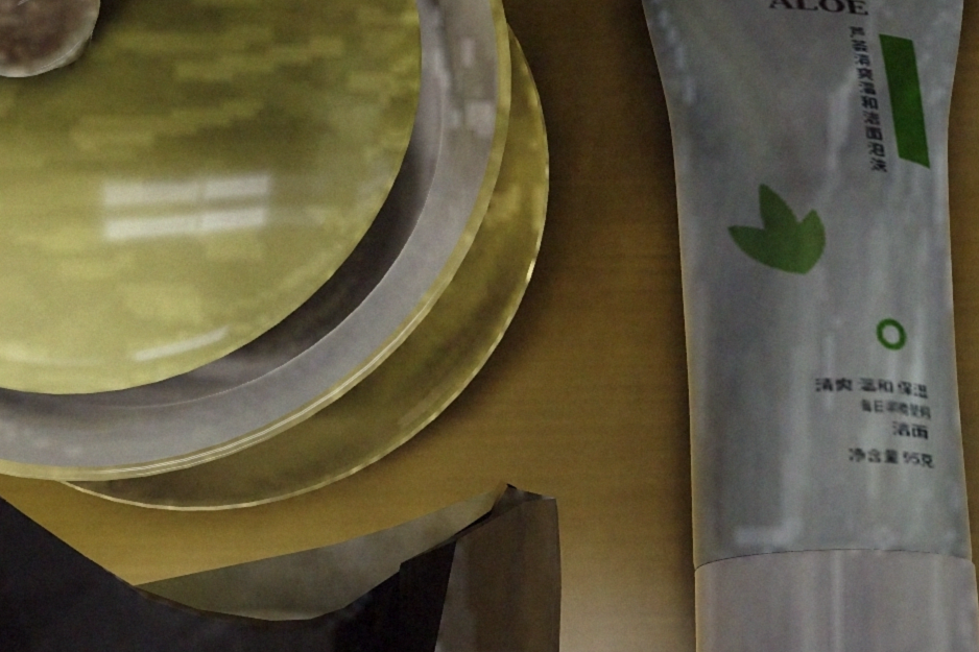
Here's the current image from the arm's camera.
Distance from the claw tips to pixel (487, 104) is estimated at 6.5 cm.
